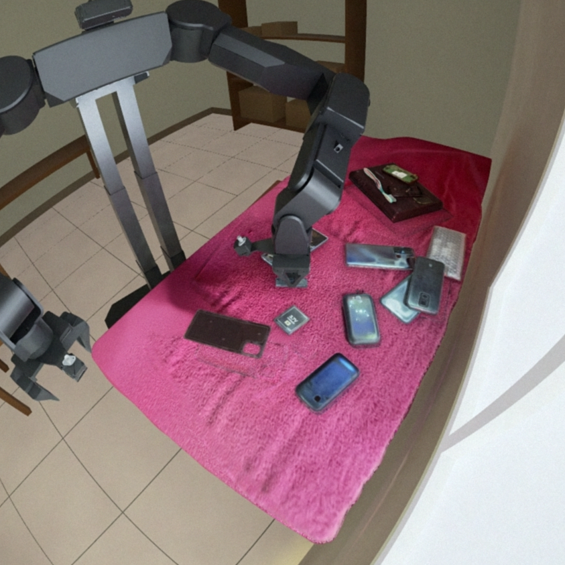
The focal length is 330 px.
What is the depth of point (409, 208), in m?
0.807
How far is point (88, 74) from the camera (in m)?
0.445
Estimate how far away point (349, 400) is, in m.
0.504
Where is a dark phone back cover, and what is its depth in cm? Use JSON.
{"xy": [211, 333], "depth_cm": 61.0}
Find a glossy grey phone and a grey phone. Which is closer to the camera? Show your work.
Glossy grey phone: at (354, 256), depth ≈ 72.4 cm
Grey phone: at (359, 328), depth ≈ 59.0 cm
Compare the depths: 59.0 < 72.4
Answer: grey phone
